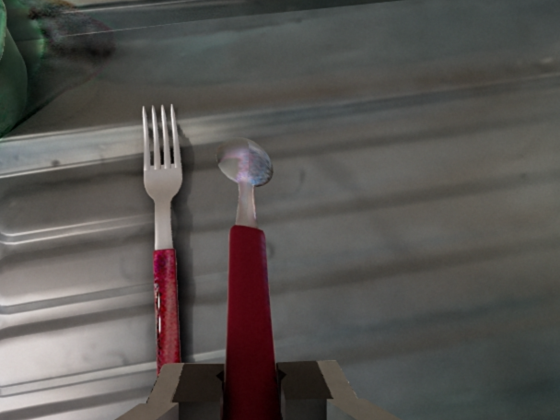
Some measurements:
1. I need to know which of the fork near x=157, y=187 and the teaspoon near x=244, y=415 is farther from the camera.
The fork
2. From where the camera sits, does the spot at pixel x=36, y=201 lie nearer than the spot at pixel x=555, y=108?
Yes
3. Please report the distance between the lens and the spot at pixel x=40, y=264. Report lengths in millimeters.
194 mm
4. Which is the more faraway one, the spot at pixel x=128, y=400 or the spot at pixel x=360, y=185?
The spot at pixel x=360, y=185
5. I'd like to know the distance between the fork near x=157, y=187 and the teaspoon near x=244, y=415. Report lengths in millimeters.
163 mm
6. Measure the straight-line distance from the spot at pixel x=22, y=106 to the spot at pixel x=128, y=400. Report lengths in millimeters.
195 mm
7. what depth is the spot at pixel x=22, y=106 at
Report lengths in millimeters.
201 mm
